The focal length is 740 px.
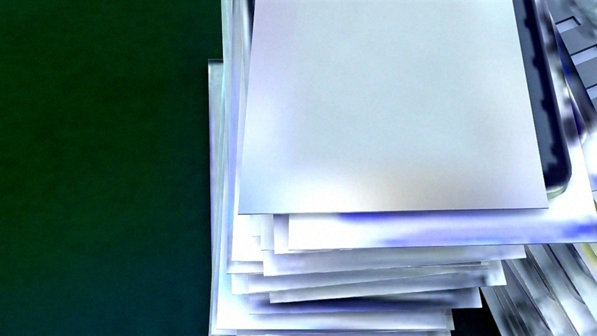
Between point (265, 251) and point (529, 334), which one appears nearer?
point (265, 251)

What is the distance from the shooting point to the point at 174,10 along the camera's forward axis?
45.0 centimetres

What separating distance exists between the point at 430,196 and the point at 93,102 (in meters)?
0.249

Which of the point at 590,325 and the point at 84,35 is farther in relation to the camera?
the point at 84,35

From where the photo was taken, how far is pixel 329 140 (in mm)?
223

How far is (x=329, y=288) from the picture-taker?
0.886 feet

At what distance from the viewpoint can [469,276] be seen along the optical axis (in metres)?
0.273

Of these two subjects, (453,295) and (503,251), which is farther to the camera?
(453,295)

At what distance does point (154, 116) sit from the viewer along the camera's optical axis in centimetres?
40.2

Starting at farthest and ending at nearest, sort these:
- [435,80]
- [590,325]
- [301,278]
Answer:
[590,325] > [301,278] > [435,80]

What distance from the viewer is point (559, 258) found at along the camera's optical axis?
29.0cm

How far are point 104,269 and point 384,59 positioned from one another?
181 millimetres

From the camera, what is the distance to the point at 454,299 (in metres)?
0.278

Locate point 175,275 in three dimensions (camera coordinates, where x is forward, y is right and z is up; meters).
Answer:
(0.349, -0.058, -0.051)

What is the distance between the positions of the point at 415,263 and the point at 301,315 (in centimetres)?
5.9

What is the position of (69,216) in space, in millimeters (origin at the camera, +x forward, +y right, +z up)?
(361, -112, -24)

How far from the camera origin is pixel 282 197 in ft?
0.701

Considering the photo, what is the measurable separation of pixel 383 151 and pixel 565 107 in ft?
0.196

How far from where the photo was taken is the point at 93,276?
34.5 centimetres

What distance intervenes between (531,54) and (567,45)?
0.263 feet

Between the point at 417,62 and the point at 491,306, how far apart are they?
158 millimetres

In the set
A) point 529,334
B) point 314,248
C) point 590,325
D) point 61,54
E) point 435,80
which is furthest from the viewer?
point 61,54

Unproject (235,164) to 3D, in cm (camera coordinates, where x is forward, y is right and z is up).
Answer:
(27.7, -2.3, 0.1)
